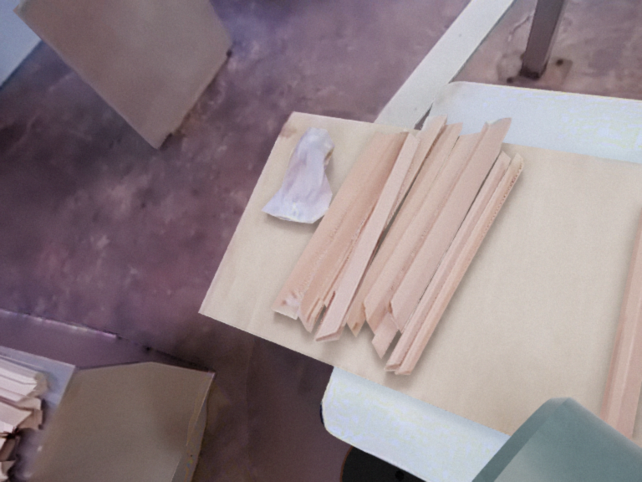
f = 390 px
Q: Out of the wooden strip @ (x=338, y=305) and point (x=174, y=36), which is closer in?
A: The wooden strip @ (x=338, y=305) sits closer.
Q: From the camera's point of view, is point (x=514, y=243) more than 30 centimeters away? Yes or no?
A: yes
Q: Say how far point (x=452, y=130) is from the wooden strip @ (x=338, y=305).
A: Around 27.6 centimeters.
